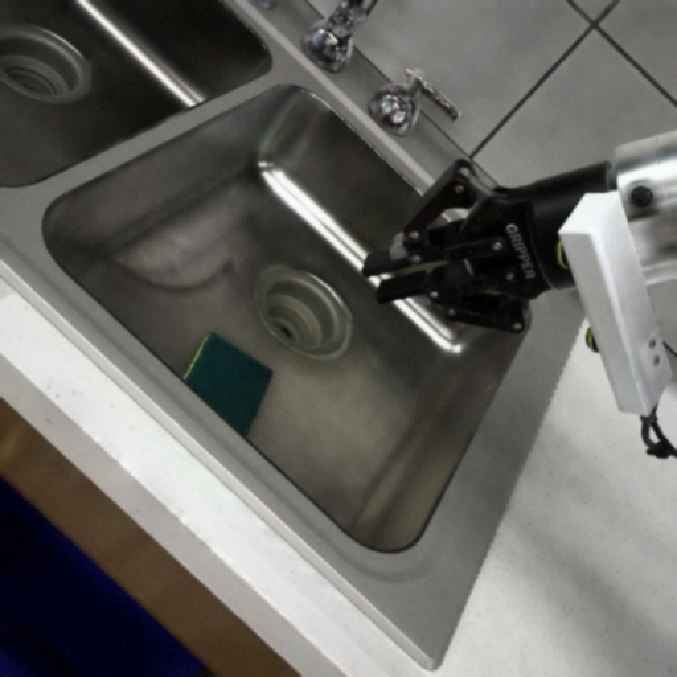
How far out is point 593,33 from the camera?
82.5cm

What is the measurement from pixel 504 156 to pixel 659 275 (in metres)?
0.49

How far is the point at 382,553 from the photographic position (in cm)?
55.2

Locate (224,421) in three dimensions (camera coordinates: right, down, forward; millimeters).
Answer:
(-78, 56, 540)

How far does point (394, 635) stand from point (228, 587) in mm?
114

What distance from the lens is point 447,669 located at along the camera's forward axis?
0.52 m

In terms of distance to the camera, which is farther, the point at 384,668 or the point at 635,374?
the point at 384,668

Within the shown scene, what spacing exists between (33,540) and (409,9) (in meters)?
0.82

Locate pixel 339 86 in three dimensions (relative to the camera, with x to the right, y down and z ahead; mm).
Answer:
(1, -276, 867)

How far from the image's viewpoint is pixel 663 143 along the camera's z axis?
45.9 centimetres

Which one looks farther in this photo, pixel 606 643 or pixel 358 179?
pixel 358 179

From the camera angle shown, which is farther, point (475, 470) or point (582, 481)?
point (582, 481)

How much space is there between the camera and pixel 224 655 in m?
0.59

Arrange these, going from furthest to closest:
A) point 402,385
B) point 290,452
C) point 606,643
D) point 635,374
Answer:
1. point 402,385
2. point 290,452
3. point 606,643
4. point 635,374

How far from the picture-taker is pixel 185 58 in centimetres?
89.4

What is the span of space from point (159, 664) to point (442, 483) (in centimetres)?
47.4

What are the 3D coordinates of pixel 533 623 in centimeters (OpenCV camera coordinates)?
(14.6, 21.3, 59.0)

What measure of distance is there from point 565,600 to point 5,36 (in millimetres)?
769

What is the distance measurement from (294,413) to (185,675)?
0.952 feet

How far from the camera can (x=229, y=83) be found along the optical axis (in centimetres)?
88.4

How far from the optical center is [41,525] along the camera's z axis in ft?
3.39

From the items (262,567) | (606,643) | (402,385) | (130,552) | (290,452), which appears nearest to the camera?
(262,567)

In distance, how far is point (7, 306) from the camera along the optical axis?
494mm
